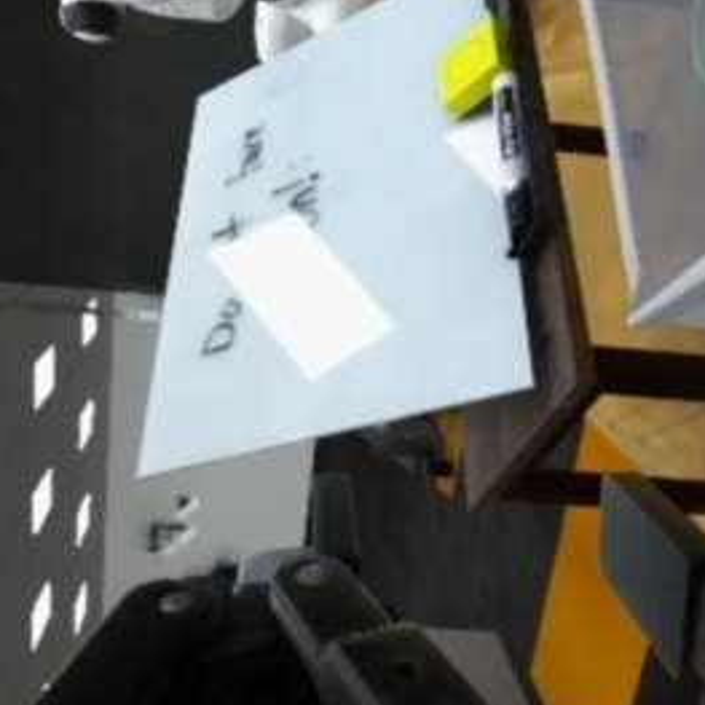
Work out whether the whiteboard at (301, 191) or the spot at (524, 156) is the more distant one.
whiteboard at (301, 191)
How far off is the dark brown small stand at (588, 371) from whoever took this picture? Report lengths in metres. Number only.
0.425
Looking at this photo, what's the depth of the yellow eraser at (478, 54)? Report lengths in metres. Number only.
0.551
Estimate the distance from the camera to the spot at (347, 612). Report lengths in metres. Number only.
0.106
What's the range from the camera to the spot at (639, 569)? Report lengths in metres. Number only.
0.147
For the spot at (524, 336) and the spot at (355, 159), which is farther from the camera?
spot at (355, 159)
